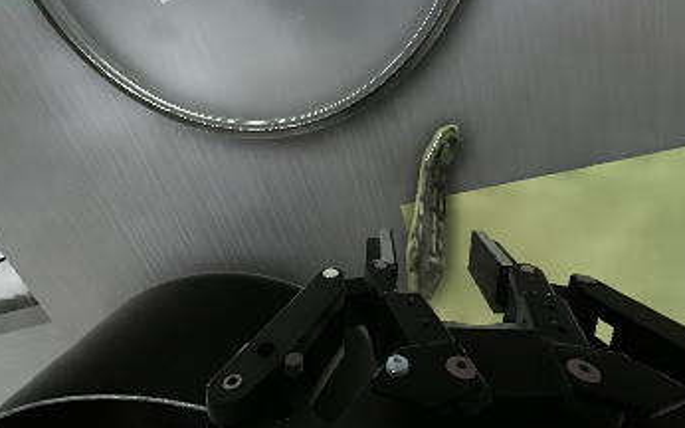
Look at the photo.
- camera to the spot at pixel (598, 306) distance pls
- Approximately 9.8 cm
- What's the range from the camera to the spot at pixel (539, 201)?
- Approximately 18.8 cm
- Which is nearest the camera out of the spot at pixel (430, 318) and the spot at pixel (375, 199)?
- The spot at pixel (430, 318)
- How far is the spot at pixel (594, 375) from where the picture was taken?
- Approximately 6.3 cm
